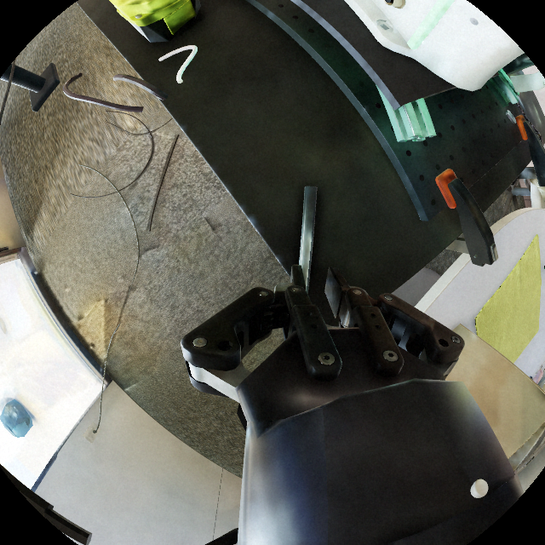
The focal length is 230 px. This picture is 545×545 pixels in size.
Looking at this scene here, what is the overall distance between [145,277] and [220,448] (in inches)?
55.37

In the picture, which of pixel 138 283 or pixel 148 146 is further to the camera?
pixel 138 283

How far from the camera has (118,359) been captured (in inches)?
46.56

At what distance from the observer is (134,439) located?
3.419 ft

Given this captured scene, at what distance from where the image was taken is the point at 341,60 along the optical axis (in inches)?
5.42

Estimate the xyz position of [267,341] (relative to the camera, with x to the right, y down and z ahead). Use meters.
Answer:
(-0.024, 0.355, 1.143)

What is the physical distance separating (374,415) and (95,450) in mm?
1603

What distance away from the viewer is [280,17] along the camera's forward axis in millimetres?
123

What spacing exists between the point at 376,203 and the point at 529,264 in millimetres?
547

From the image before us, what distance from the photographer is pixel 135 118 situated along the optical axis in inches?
33.19

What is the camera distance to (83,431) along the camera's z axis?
2.546 ft

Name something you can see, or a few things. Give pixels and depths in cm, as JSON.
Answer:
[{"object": "yellow cloth", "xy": [504, 323], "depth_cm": 34.3}]

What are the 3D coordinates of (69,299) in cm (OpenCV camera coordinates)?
(-131.5, 17.4, 107.9)

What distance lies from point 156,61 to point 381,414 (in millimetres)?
298

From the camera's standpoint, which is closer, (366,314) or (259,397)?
(259,397)

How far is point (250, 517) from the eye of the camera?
29 millimetres

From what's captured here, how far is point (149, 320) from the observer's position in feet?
3.641

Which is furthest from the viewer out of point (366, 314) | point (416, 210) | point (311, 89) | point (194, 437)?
point (194, 437)
